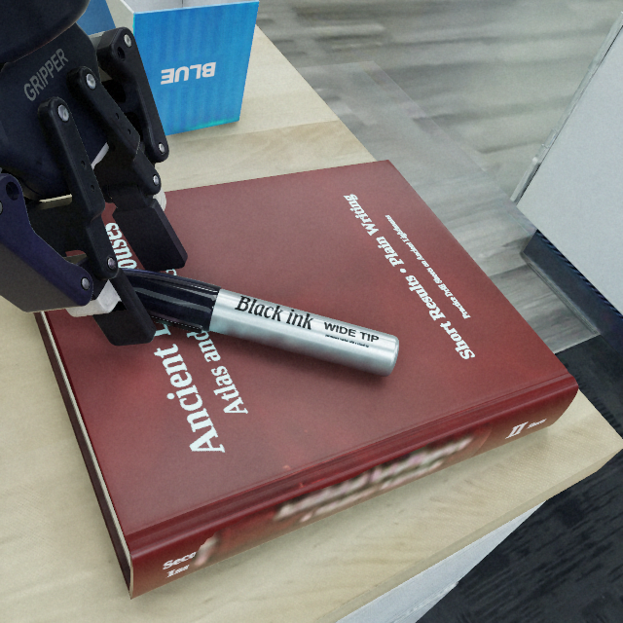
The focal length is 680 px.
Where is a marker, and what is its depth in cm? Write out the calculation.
Location: (252, 322)
Opposite edges: (214, 309), (396, 358)
Size in the image = √((396 - 214)² + (358 - 309)²) = 188 px
Physical size ≈ 8.8 cm
Depth = focal length × physical size / size in the image = 680 × 8.8 / 188 = 31.8 cm
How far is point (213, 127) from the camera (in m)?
0.503
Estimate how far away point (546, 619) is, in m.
1.239
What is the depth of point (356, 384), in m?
0.325
